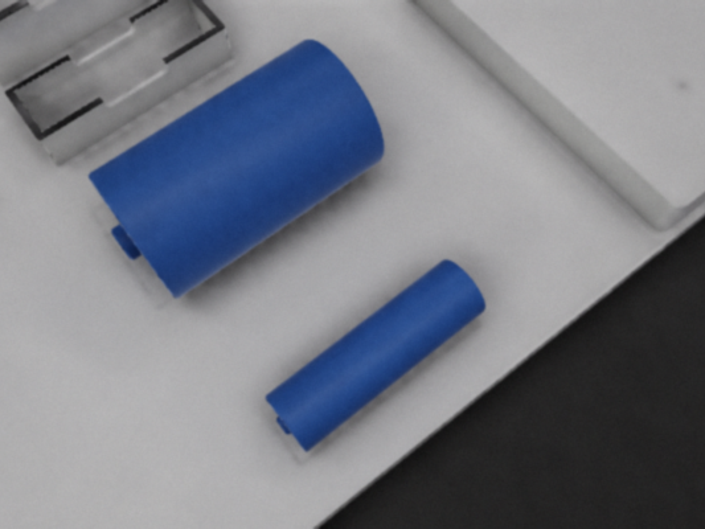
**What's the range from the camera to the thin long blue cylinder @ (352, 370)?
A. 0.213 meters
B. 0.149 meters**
B. 0.149 meters

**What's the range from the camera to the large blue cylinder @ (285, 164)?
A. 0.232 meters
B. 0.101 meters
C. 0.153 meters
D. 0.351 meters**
C. 0.153 meters

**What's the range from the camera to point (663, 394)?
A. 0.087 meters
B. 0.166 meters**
B. 0.166 meters

